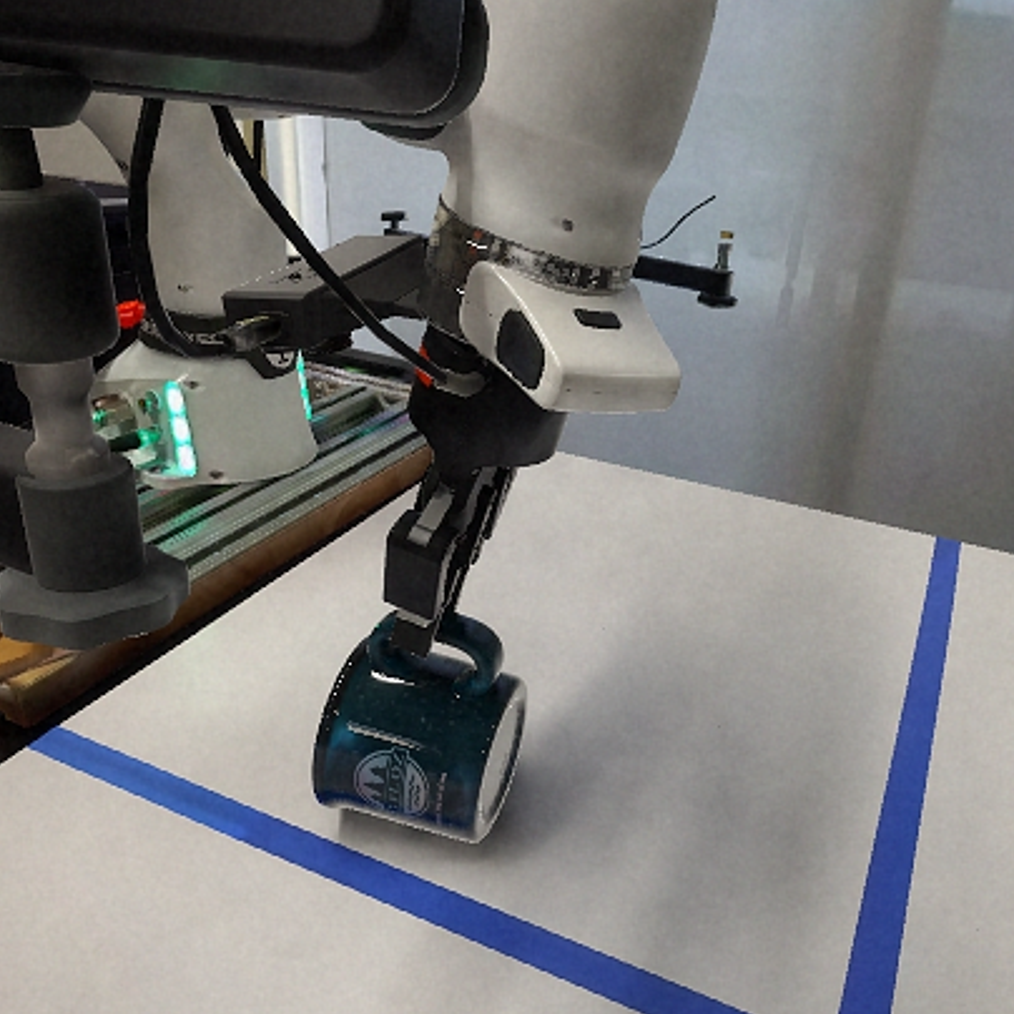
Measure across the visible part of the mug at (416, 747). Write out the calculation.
Actual size ~ 11.9 cm
Endpoints: (398, 822), (449, 613)
Apparent size = sqrt((449 - 398)**2 + (822 - 613)**2) = 215 px
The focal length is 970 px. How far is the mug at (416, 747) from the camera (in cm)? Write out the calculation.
Distance from the camera = focal length * actual size / apparent size = 970 * 11.9 / 215 = 53.7 cm
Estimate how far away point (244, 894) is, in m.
0.51
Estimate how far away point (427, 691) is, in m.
0.52
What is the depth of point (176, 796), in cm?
57.2
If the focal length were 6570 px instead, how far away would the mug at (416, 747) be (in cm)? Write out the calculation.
Distance from the camera = focal length * actual size / apparent size = 6570 * 11.9 / 215 = 363.6 cm
